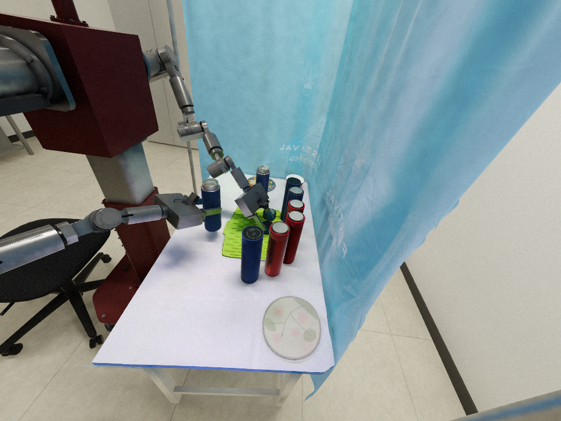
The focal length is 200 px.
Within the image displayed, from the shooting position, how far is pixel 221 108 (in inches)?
41.54

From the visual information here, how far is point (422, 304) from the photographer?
149.3 cm

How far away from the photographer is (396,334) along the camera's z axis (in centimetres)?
137.0

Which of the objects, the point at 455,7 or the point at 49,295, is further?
the point at 49,295

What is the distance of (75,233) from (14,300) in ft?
2.452

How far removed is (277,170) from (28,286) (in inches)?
47.62

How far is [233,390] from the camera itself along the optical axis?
0.936m

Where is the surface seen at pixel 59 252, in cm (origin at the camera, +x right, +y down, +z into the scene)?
(-102.5, 18.7, 99.8)

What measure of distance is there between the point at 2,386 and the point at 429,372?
216.0 centimetres

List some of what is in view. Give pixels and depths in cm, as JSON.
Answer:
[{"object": "red thermos", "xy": [280, 246], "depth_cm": 64.3}, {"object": "pale round disc", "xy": [285, 328], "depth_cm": 61.5}, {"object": "dark blue thermos", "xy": [215, 201], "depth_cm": 71.5}]

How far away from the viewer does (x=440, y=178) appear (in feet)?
0.946

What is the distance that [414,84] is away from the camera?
0.390 m

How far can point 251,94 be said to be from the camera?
1.002 metres

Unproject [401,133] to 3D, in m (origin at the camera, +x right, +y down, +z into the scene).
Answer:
(0.258, -0.166, 0.410)

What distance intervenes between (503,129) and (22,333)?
1855 mm

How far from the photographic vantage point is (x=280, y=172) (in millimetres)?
1266

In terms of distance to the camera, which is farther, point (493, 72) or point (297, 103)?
point (297, 103)

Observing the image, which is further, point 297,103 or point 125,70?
point 297,103
